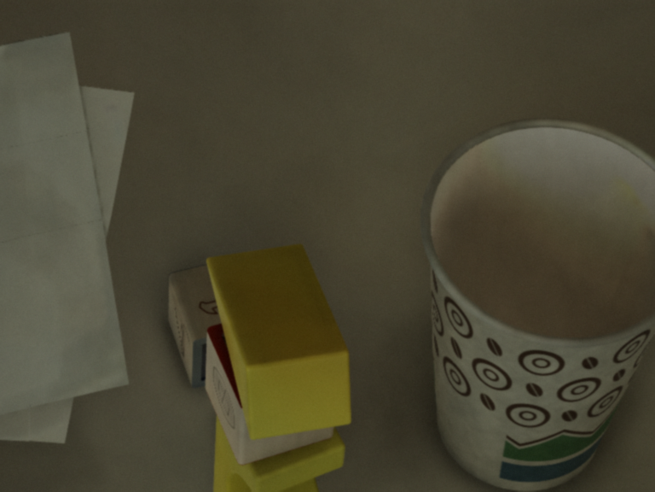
Estimate the distance between the camera and the yellow block located at (292, 321).
Approximately 28.3 inches
Please report the distance between the lens and the white paper cup located at (518, 356).
Approximately 31.7 inches
Depth estimate for the surface at (412, 26), please.
Approximately 39.8 inches
How far do you reckon the white paper cup located at (518, 356) is from the yellow block located at (292, 321)?
Approximately 4.4 inches
please estimate depth for the surface at (248, 75)
Approximately 39.1 inches
Depth estimate for the surface at (164, 266), please.
Approximately 36.9 inches
I'm trying to figure out if the surface at (38, 200) or the surface at (425, 307) is closer to the camera. Which?
The surface at (38, 200)
Say the depth of the surface at (125, 146).
Approximately 38.1 inches
